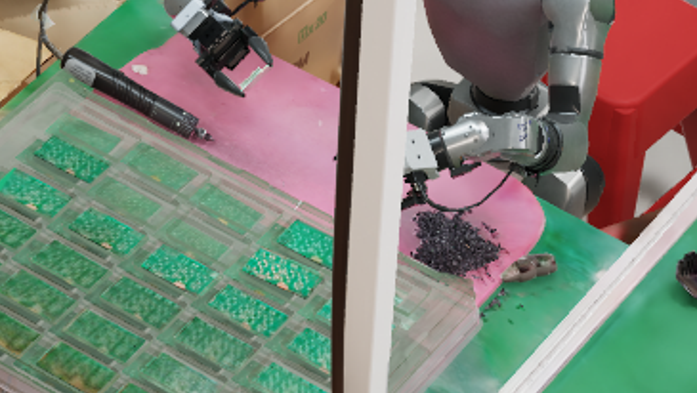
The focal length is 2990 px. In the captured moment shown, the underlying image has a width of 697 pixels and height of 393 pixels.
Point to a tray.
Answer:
[235,212]

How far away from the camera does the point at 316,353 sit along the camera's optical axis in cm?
362.0

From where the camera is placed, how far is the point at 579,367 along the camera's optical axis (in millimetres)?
3720

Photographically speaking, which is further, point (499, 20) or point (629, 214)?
point (629, 214)

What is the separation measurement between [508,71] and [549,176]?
198 mm

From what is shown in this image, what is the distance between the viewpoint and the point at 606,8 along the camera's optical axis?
377.0 centimetres

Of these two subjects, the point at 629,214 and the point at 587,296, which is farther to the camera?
the point at 629,214

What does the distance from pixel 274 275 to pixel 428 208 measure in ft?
0.906

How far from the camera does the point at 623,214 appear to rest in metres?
4.664

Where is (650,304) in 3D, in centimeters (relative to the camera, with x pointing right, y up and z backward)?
(38.4, -13.7, -380.0)

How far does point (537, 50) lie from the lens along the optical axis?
3.885 m

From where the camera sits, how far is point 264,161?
3933 mm

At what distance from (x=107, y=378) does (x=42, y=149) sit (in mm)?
403

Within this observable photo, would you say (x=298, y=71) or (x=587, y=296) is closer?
(x=587, y=296)

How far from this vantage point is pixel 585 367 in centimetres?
372.0

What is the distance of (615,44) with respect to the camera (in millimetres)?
4624

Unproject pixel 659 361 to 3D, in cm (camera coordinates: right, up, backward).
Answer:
(38.9, -20.6, -373.2)

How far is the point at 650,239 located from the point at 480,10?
1.215ft
